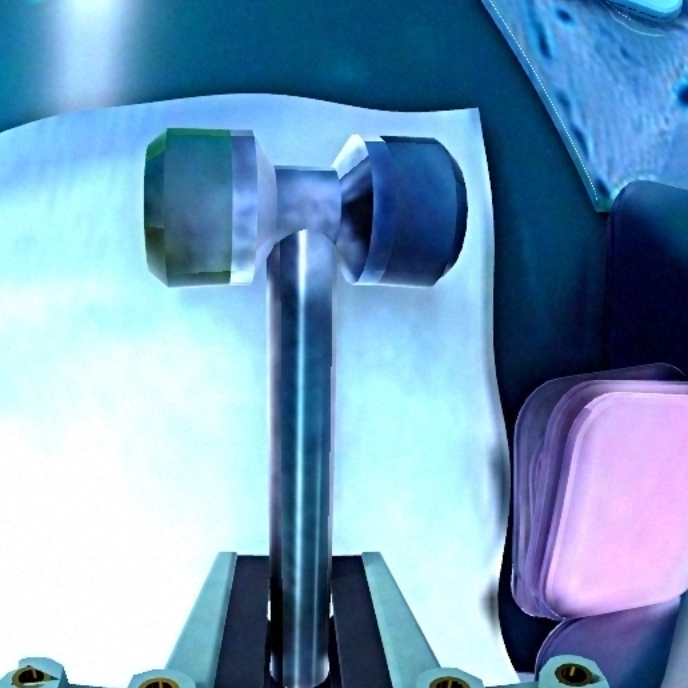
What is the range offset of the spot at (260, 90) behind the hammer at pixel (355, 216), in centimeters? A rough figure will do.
about 3 cm
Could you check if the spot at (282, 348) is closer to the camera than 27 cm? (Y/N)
Y
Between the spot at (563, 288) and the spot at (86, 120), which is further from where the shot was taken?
the spot at (563, 288)
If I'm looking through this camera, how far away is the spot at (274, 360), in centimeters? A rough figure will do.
about 11 cm
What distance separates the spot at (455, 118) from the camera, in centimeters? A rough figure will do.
about 14 cm
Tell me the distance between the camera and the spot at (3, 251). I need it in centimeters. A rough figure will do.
about 12 cm
